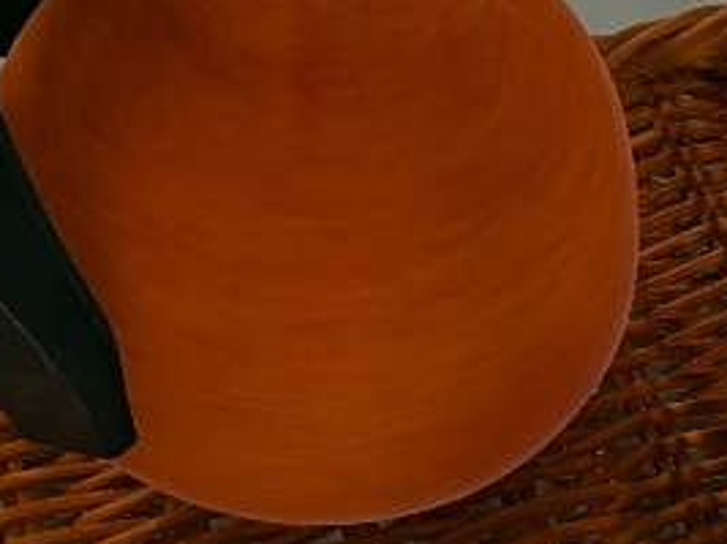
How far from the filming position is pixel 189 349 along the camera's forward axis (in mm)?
222

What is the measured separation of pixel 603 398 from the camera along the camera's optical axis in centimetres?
29.0

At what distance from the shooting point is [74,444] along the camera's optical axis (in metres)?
0.24

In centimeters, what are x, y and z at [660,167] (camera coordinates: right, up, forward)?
(4.9, 1.7, 32.1)

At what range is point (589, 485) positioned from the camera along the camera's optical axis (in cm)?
28.2

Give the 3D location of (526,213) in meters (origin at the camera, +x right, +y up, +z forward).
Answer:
(0.019, 0.007, 0.224)

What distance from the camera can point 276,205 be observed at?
0.711 ft

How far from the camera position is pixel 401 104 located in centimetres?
21.9

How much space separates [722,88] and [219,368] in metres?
0.14

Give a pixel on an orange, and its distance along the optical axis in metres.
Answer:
[344, 251], 0.217 metres

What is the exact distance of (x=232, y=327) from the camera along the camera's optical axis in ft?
0.72

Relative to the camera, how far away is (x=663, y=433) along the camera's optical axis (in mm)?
288
